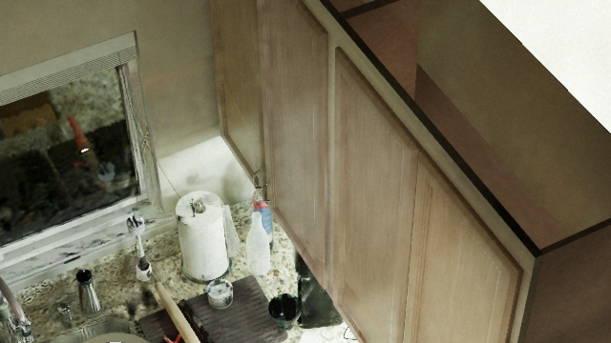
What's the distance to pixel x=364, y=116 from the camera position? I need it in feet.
8.6
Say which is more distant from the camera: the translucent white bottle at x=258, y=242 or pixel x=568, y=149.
translucent white bottle at x=258, y=242
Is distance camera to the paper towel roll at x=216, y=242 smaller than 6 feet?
No.
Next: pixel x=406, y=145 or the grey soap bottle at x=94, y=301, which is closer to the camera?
pixel x=406, y=145
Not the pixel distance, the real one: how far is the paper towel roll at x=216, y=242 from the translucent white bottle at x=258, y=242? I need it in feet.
0.5
